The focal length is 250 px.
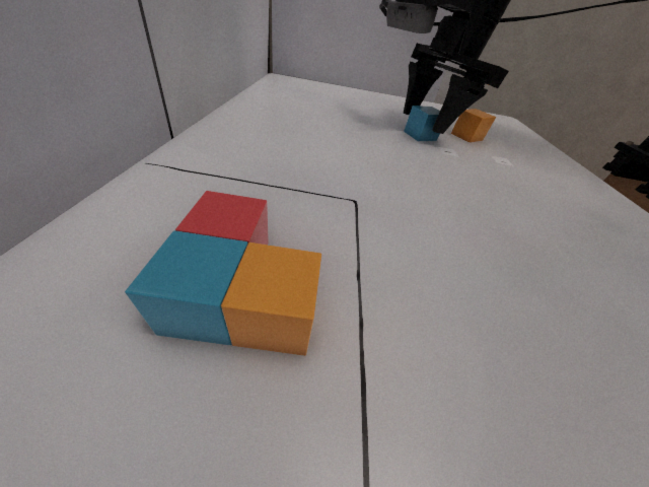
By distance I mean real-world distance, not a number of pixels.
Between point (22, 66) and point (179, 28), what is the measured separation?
0.17 meters

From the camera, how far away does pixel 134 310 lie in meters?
0.14

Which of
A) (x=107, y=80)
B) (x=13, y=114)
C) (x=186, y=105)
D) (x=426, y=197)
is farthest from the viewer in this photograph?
(x=186, y=105)

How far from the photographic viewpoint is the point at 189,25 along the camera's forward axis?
278mm

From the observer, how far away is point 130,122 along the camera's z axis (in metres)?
0.23

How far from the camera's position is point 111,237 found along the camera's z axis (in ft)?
0.57

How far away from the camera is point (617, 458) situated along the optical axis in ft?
0.39

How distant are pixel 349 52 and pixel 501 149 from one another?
38.8 cm

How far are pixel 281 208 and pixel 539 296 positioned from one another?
21.7cm

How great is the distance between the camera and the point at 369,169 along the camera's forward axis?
0.30 metres

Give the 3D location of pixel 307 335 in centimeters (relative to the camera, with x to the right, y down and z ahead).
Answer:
(-0.8, 4.3, 11.7)

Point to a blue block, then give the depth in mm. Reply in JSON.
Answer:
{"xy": [194, 271], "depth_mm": 115}

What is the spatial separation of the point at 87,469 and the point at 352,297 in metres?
0.14

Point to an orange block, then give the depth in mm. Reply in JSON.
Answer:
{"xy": [475, 121], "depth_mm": 405}

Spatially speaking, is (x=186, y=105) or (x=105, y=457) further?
(x=186, y=105)

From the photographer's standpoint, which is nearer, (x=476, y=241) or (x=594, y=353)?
(x=594, y=353)

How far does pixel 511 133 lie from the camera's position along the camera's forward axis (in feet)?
1.64

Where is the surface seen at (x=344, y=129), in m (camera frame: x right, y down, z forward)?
(0.031, -0.178, 0.388)

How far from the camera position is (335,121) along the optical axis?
40.9 centimetres
